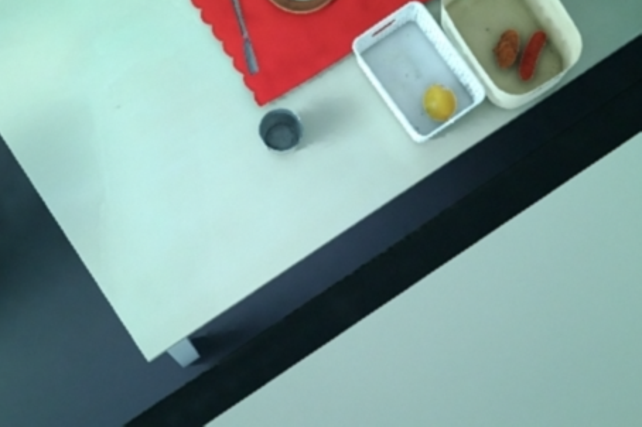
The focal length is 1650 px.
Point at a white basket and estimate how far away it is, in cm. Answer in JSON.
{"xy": [386, 58], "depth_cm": 296.7}
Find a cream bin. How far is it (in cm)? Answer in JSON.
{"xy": [480, 7], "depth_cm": 298.4}
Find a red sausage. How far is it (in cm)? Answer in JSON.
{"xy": [530, 64], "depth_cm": 293.7}
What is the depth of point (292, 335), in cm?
362.3
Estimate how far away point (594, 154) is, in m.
3.694
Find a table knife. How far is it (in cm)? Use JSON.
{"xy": [246, 47], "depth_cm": 297.1}
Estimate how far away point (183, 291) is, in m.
2.892
